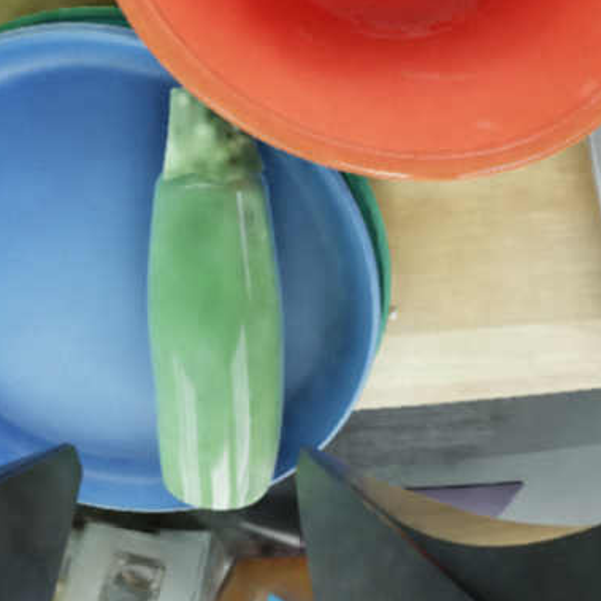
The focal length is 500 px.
What's the straight distance from the cucumber located at x=230, y=219 over to the surface at x=363, y=298, in centimetres? Reply in plain English.
The cucumber located at x=230, y=219 and the surface at x=363, y=298 are 5.0 centimetres apart.
how far is it the surface at x=482, y=108 to the surface at x=401, y=53
Answer in centimetres. Reply in plain English.
The actual distance between the surface at x=482, y=108 and the surface at x=401, y=53 is close to 2.9 centimetres.
Quick one: how much further out is the surface at x=325, y=340 than the cucumber located at x=230, y=219, in centimetres? Reply in plain English.
The depth of the surface at x=325, y=340 exceeds that of the cucumber located at x=230, y=219 by 5.5 centimetres.
